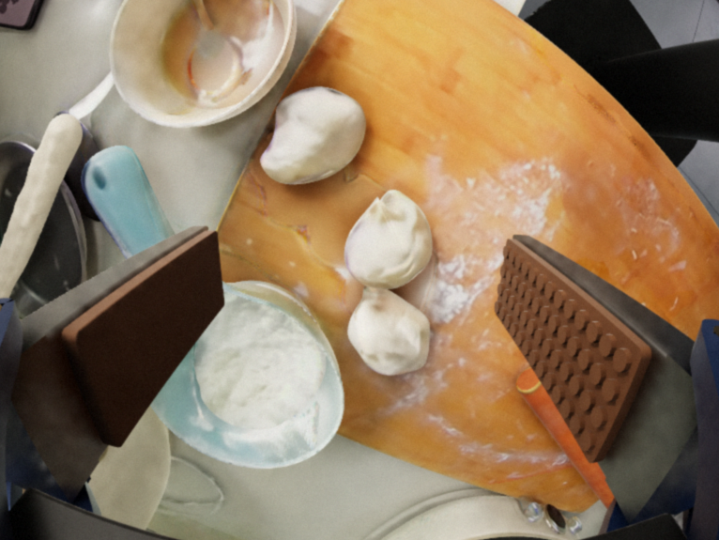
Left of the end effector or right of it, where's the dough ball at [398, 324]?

right

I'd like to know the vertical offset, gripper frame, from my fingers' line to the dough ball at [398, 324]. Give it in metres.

down 0.10 m

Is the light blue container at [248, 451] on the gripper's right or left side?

left

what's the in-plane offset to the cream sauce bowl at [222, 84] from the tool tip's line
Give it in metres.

left 0.10 m / up 0.08 m

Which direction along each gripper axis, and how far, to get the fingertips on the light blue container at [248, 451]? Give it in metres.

left 0.09 m / down 0.20 m / forward 0.11 m

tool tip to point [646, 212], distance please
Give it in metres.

0.31 m

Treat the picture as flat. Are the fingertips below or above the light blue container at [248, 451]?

above

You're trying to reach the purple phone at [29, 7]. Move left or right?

left

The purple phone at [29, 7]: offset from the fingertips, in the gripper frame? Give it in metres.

left 0.34 m / up 0.22 m / forward 0.19 m

